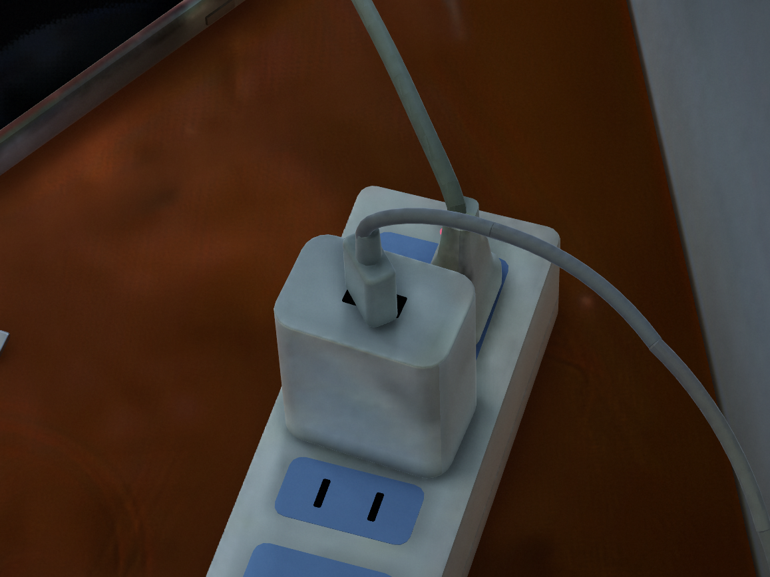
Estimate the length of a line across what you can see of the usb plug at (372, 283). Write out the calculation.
Physical span ≈ 2.1 cm
Opposite edges: (353, 233), (387, 322)
Span in pixels = √((387 − 353)² + (322 − 233)²) = 95 px
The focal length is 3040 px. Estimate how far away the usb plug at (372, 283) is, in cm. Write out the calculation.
Depth = focal length × physical span ÷ span in pixels = 3040 × 2.1 ÷ 95 = 67.2 cm
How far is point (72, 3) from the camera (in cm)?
79.4
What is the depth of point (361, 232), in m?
0.635
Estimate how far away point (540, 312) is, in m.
0.720
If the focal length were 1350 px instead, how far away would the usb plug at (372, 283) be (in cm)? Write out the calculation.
Depth = focal length × physical span ÷ span in pixels = 1350 × 2.1 ÷ 95 = 29.8 cm
